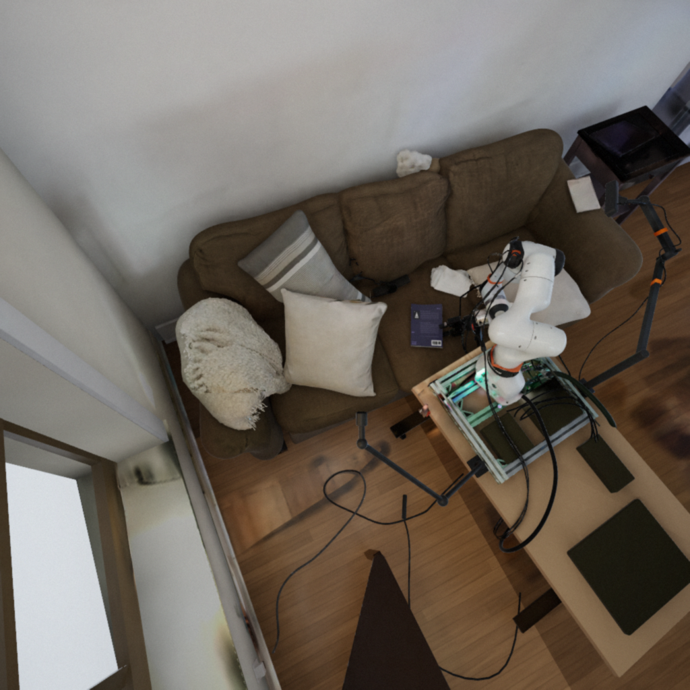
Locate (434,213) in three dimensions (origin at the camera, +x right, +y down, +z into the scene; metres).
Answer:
(0.431, -0.633, 2.185)

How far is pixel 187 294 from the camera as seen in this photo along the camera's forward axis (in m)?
2.006

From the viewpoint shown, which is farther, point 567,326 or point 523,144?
point 567,326

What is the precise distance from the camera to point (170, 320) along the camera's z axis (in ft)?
8.229

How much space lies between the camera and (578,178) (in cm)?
233.3

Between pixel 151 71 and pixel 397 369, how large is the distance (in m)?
1.485

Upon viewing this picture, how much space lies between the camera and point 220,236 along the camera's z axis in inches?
73.90

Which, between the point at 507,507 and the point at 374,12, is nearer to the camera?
the point at 374,12

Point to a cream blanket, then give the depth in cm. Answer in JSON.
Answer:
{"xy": [230, 377], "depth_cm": 174.0}

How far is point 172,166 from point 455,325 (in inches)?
53.92

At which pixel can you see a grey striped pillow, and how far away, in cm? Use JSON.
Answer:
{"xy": [290, 244], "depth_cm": 187.1}

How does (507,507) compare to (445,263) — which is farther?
(445,263)

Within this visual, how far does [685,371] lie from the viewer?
275.6cm

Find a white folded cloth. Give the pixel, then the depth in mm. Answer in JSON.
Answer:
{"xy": [446, 275], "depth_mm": 2346}

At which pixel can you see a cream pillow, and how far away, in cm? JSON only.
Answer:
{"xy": [345, 345], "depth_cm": 190.9}

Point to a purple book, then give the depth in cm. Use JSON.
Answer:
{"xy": [428, 329], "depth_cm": 221.5}

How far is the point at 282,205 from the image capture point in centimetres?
212.6

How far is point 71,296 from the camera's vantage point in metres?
1.417

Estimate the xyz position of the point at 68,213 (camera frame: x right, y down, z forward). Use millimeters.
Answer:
(-995, -474, 1627)

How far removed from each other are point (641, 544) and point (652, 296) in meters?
0.892

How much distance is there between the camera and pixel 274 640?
6.870ft

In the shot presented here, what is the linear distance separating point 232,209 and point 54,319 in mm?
992
